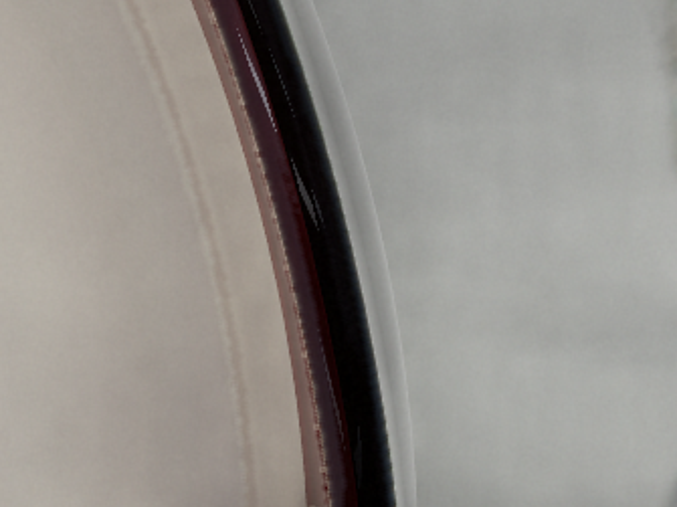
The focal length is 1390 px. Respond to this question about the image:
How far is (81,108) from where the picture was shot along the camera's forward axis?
0.419 ft

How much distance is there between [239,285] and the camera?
0.113m

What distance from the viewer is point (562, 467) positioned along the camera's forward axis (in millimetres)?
188

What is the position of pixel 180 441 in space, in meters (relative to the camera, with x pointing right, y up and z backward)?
(-0.015, -0.017, -0.128)

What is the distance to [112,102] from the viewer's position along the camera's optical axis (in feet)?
0.407

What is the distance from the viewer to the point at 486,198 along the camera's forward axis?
0.180 metres

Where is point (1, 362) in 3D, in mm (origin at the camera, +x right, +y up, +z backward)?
(-36, -12, -147)

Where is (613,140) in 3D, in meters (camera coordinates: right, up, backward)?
(0.034, 0.014, -0.174)

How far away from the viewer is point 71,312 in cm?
13.6

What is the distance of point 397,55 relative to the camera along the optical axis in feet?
0.584

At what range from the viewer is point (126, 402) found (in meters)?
0.133

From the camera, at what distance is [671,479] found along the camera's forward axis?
0.185 meters
